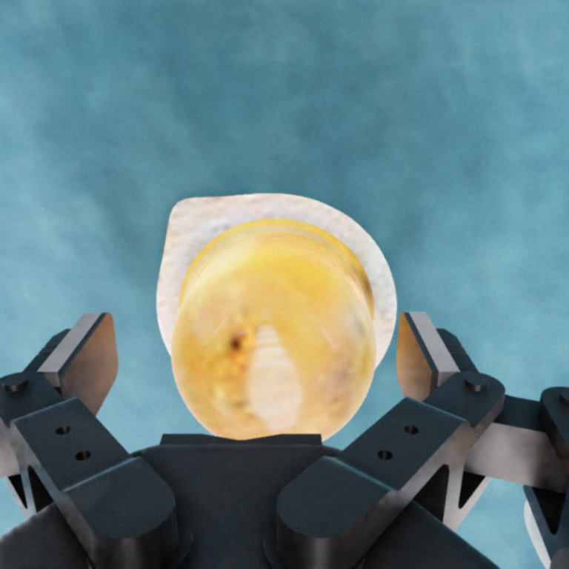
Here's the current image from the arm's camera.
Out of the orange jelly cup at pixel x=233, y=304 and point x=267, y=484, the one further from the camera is the orange jelly cup at pixel x=233, y=304.
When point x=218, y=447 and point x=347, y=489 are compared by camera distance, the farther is point x=218, y=447.
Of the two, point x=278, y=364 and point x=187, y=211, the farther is point x=187, y=211.
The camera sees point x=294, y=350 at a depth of 0.149 metres.
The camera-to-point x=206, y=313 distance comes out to 0.155 metres.
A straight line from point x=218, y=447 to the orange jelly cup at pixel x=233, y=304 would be 0.055 metres long.
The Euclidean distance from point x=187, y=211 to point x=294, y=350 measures 0.070 metres.
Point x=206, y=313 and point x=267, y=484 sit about 0.069 metres from each other.
